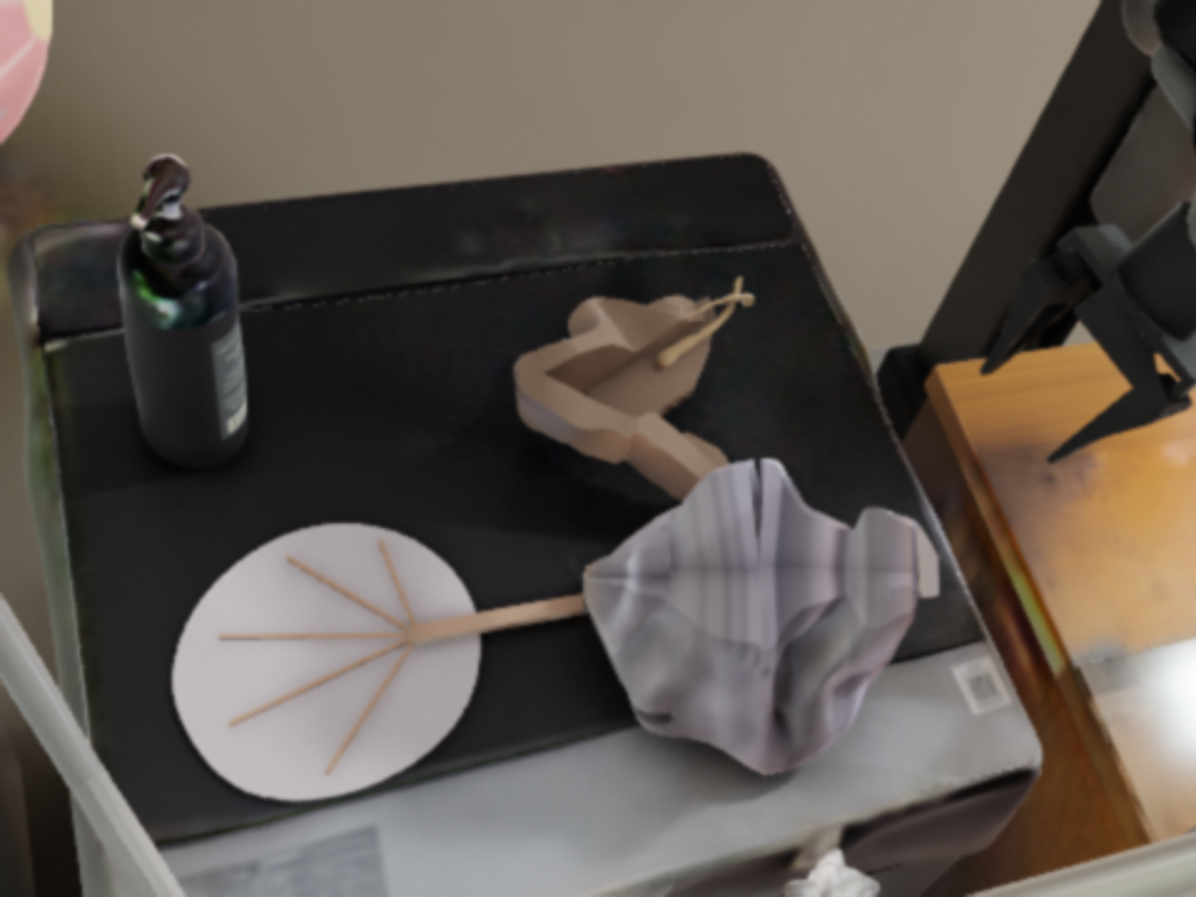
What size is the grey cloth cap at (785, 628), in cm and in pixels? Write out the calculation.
Actual span ≈ 16.3 cm
Edge pixels: (640, 529), (869, 685)
Apparent span = √((869 − 640)² + (685 − 529)²) = 277 px
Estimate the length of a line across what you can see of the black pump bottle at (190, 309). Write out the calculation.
Actual span ≈ 6.2 cm
Edge pixels: (122, 315), (239, 305)
Apparent span = √((239 − 122)² + (315 − 305)²) = 117 px
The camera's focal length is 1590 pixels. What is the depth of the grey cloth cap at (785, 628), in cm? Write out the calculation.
Distance = focal length × actual span / apparent span = 1590 × 16.3 / 277 = 93.6 cm
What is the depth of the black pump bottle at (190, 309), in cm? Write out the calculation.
Distance = focal length × actual span / apparent span = 1590 × 6.2 / 117 = 84.3 cm
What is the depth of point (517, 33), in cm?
242.9
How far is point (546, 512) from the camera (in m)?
1.016
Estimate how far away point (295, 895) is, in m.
0.847
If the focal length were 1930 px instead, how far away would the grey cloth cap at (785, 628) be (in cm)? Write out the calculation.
Distance = focal length × actual span / apparent span = 1930 × 16.3 / 277 = 113.6 cm
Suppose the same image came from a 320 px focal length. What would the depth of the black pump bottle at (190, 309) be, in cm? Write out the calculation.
Distance = focal length × actual span / apparent span = 320 × 6.2 / 117 = 17.0 cm
